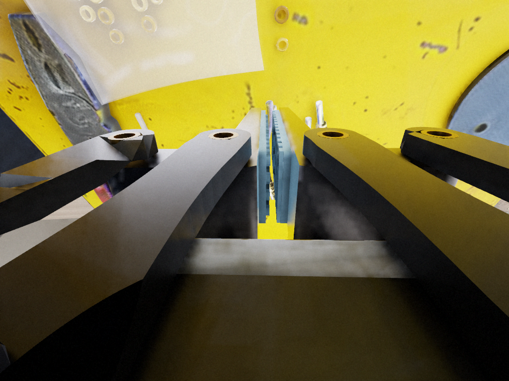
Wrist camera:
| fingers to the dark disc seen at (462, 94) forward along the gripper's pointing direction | 32 millimetres |
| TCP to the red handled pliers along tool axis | 18 millimetres |
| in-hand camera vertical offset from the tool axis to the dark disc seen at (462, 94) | 15 millimetres up |
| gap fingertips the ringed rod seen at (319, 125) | 45 millimetres |
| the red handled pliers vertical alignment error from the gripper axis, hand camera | 26 millimetres up |
